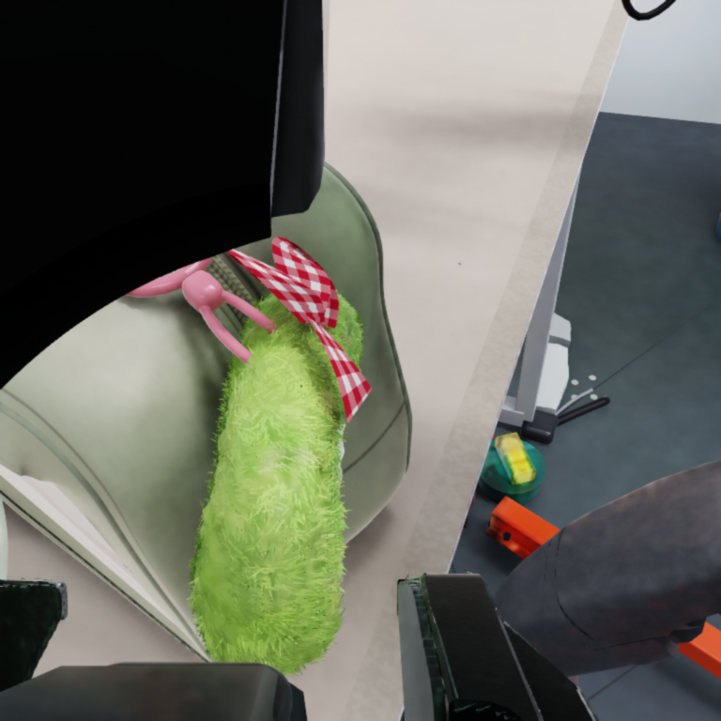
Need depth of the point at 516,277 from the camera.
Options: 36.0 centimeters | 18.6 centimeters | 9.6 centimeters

36.0 centimeters

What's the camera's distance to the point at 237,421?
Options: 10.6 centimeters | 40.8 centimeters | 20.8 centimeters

10.6 centimeters

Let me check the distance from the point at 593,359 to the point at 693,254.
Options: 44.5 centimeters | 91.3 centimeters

44.5 centimeters

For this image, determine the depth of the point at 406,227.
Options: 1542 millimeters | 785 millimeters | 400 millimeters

400 millimeters

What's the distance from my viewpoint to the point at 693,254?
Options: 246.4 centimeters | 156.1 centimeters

156.1 centimeters

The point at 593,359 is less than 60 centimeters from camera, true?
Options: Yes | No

No

